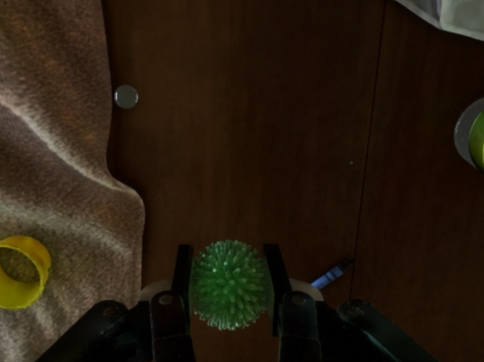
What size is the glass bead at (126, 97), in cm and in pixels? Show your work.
Real size ≈ 1.8 cm
Edge pixels: (121, 86), (131, 107)
Apparent size = √((131 - 121)² + (107 - 86)²) = 23 px
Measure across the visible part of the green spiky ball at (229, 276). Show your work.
Real size ≈ 3.9 cm
Edge pixels: (229, 240), (229, 329)
Apparent size = 329 - 240 = 89 px
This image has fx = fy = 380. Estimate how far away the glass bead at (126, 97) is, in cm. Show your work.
Distance = focal length · real size / apparent size = 380 · 1.8 / 23 = 29.7 cm
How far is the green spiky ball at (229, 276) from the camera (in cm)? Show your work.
Distance = focal length · real size / apparent size = 380 · 3.9 / 89 = 16.7 cm
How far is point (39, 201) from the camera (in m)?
0.311
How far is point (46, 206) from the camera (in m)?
0.311
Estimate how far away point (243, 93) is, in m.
0.301
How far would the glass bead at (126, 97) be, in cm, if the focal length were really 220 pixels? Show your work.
Distance = focal length · real size / apparent size = 220 · 1.8 / 23 = 17.2 cm
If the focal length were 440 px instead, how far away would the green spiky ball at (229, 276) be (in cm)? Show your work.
Distance = focal length · real size / apparent size = 440 · 3.9 / 89 = 19.3 cm
